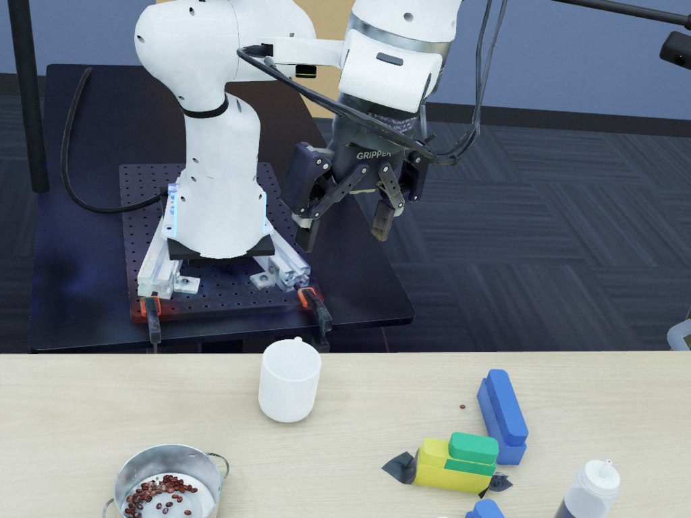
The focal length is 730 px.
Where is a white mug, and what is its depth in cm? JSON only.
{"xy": [294, 371], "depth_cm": 103.6}
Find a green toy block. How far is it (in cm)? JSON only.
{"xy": [484, 452], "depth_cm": 91.2}
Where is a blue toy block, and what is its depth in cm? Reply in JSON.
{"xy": [494, 408], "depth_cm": 102.7}
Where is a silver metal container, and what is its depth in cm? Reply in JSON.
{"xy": [179, 461], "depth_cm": 89.6}
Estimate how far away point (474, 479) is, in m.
0.94
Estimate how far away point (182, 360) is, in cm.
106.8
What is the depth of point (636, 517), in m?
0.96
